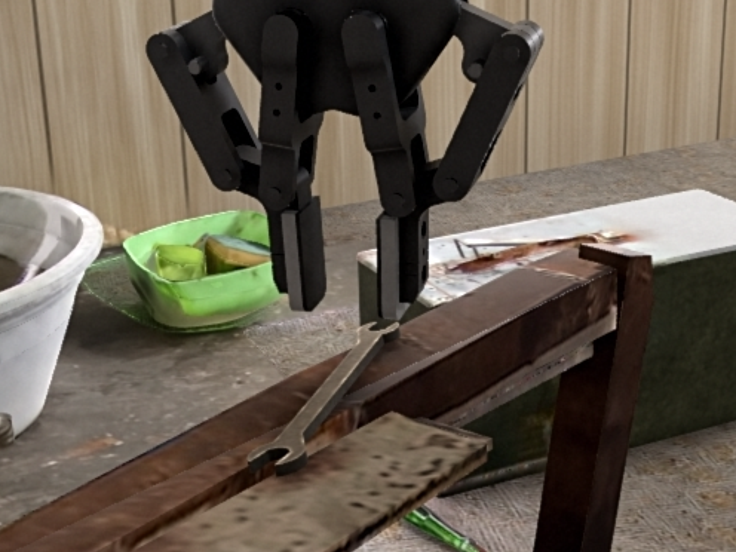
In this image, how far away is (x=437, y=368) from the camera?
1.606 feet

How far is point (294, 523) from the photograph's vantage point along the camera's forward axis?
0.371 meters

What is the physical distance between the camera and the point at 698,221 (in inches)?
50.74

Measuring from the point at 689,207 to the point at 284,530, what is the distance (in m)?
1.035

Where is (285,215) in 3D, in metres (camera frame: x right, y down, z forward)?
(-0.028, -0.021, 0.447)

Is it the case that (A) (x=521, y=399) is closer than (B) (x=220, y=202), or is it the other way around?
(A) (x=521, y=399)

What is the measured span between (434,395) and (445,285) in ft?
2.149

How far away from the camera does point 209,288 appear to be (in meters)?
1.463

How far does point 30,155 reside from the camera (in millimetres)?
1744

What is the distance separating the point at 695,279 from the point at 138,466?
88.8cm

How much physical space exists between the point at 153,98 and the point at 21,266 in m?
0.446

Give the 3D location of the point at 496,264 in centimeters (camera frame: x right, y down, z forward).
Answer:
(11.5, -1.0, 119.1)

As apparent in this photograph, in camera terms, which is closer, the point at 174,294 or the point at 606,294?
the point at 606,294

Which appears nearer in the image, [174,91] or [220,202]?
[174,91]

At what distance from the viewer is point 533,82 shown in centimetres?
206.7

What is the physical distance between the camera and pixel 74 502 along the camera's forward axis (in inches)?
15.42

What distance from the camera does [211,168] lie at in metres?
0.448
